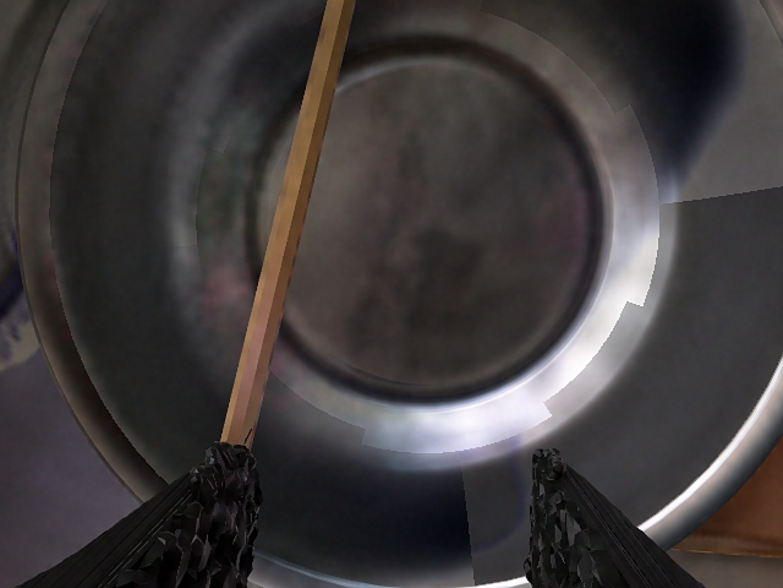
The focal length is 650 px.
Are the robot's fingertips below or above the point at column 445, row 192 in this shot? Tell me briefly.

The robot's fingertips appear below the point at column 445, row 192 in the shot.

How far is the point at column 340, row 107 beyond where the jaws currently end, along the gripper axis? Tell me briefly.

Looks like 5.9 inches.

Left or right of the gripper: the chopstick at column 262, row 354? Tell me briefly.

Left, I think.

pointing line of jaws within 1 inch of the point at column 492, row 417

Nope.

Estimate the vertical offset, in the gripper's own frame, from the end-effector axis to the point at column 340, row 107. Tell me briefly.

Shift 1.0 inches up to line up.

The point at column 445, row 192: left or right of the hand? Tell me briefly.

For the point at column 445, row 192, it's right.

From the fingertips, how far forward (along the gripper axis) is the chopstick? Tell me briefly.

Around 2.3 inches to go.

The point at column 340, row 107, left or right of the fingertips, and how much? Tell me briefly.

Something like 0.9 inches left.

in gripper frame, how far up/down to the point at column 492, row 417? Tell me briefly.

It's 2.6 inches down.

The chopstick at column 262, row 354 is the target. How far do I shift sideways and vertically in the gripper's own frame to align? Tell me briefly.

Move 1.3 inches left and 0.6 inches down.

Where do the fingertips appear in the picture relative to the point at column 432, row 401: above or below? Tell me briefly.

The fingertips appear below the point at column 432, row 401 in the picture.

